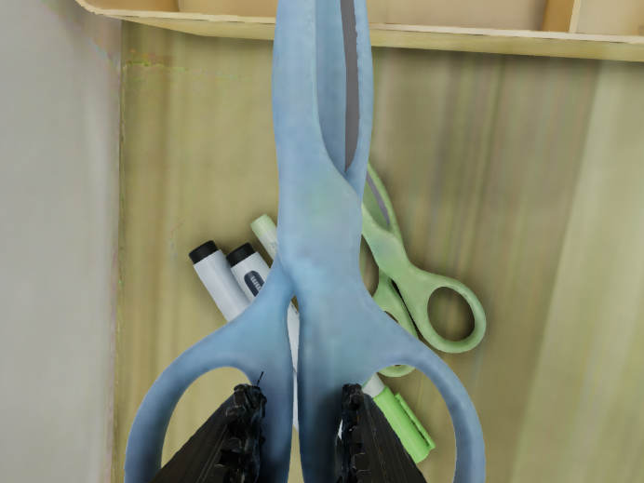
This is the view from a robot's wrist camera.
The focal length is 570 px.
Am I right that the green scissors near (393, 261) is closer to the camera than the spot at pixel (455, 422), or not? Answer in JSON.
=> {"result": false}
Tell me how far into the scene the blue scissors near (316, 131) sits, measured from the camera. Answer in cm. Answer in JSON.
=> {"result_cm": 10.4}
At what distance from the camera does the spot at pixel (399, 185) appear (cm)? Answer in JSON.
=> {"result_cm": 26.5}
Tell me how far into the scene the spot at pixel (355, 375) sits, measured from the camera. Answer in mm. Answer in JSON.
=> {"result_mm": 98}
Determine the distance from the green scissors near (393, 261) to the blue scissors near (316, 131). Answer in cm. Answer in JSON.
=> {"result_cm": 16.5}
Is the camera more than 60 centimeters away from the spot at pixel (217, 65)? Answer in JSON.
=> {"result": false}
